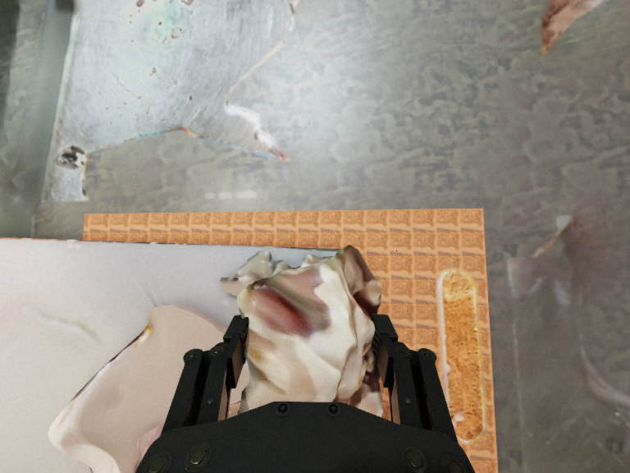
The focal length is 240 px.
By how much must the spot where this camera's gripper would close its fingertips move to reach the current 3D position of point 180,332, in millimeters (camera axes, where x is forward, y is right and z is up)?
(67, -110, -31)

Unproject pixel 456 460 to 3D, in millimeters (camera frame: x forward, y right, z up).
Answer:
(67, 39, -62)

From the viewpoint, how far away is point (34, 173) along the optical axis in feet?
0.83

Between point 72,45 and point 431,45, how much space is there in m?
0.37

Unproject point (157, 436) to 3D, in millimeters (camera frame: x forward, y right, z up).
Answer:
(181, -117, -148)

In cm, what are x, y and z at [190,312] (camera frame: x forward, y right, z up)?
(20.4, -10.4, -6.3)

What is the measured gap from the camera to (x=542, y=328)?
212 millimetres

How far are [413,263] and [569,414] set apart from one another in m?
0.18

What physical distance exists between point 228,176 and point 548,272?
0.30m

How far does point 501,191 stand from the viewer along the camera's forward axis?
22.2 centimetres

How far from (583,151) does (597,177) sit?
26 millimetres

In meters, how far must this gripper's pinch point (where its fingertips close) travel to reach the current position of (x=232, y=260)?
0.12

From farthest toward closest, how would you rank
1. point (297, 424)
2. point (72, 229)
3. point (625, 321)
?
1. point (72, 229)
2. point (625, 321)
3. point (297, 424)

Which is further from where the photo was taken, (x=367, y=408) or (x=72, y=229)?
(x=72, y=229)

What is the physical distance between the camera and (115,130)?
25.1 cm

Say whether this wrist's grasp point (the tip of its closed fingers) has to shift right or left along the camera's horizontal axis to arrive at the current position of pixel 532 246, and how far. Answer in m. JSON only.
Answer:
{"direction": "right", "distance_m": 0.196}

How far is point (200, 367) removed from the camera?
101 mm

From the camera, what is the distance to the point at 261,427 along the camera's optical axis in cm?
7.4

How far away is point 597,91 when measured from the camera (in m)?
0.22

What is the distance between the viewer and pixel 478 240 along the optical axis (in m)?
0.22

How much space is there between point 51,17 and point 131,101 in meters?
0.14

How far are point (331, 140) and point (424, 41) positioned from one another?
0.429 ft

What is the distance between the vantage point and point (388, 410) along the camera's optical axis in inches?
8.41

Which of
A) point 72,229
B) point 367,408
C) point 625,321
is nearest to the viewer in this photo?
point 367,408

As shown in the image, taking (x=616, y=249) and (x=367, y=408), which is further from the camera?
(x=616, y=249)

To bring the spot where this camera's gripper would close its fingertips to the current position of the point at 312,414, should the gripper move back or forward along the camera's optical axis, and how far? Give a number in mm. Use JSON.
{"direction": "back", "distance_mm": 58}

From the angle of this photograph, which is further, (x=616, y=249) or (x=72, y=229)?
(x=72, y=229)
